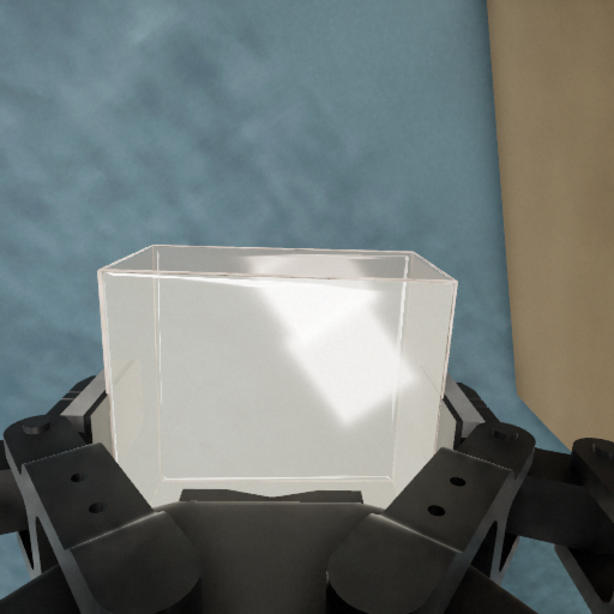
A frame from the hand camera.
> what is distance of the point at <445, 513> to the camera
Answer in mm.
73 mm
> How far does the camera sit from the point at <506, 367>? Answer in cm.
29.6 cm
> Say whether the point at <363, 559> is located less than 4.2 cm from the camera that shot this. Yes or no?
no
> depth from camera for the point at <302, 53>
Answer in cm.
25.1 cm
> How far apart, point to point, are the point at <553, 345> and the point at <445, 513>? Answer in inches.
7.5 in
